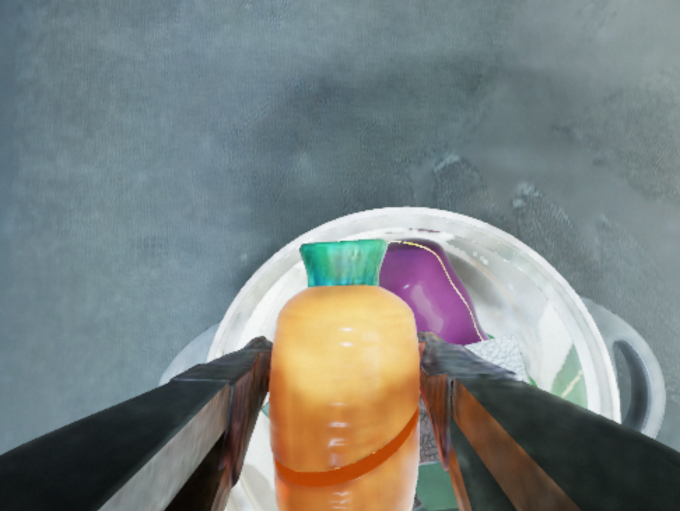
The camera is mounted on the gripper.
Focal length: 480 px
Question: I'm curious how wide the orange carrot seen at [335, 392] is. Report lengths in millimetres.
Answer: About 32mm

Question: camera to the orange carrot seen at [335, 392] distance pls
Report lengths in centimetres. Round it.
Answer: About 9cm

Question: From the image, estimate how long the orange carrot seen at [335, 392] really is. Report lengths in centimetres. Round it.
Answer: About 5cm

